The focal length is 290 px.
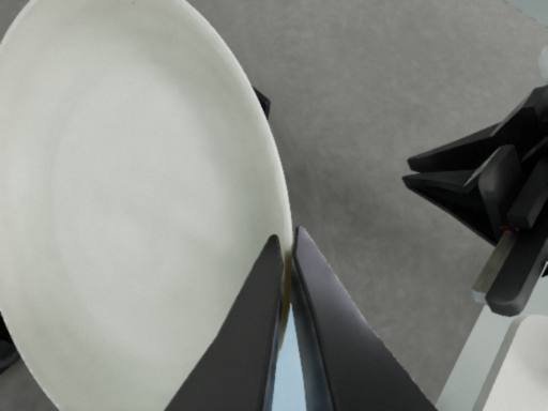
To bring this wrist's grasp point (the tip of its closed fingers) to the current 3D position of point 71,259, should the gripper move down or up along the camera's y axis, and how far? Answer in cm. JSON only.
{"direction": "down", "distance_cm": 2.0}

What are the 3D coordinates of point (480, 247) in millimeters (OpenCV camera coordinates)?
(244, 50, 339)

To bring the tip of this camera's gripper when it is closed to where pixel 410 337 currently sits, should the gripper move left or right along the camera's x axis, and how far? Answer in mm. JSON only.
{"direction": "right", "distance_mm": 136}

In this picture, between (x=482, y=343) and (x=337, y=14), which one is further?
(x=482, y=343)

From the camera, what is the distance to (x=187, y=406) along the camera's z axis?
42 millimetres

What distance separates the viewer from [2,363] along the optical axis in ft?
0.76

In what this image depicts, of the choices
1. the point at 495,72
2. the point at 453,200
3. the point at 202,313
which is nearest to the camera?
the point at 202,313

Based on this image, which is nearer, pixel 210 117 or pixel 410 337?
pixel 210 117

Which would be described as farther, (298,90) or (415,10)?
(415,10)

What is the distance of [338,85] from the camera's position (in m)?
0.40

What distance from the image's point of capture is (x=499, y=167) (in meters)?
0.13

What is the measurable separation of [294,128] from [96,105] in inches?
10.07

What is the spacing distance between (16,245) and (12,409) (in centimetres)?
16.6

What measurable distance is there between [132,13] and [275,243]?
109 mm

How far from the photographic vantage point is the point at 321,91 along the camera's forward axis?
1.297 ft

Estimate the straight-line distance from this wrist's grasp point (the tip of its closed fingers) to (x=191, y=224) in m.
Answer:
0.06

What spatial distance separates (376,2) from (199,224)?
534 mm

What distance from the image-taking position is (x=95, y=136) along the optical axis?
14.8 cm

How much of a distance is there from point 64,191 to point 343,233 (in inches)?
10.16

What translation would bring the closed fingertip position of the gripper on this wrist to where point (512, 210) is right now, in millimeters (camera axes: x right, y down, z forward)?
(102, -10, 41)

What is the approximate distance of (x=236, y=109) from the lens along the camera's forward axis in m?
0.11

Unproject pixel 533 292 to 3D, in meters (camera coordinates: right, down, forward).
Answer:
(1.028, 0.345, 1.136)

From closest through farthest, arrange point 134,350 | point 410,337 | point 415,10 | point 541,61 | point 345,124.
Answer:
1. point 541,61
2. point 134,350
3. point 410,337
4. point 345,124
5. point 415,10

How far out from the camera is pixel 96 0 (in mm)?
115

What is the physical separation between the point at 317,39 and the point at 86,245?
0.42 meters

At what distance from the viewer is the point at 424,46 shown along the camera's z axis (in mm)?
453

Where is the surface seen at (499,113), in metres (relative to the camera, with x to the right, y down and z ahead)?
(0.330, -0.134, 0.421)
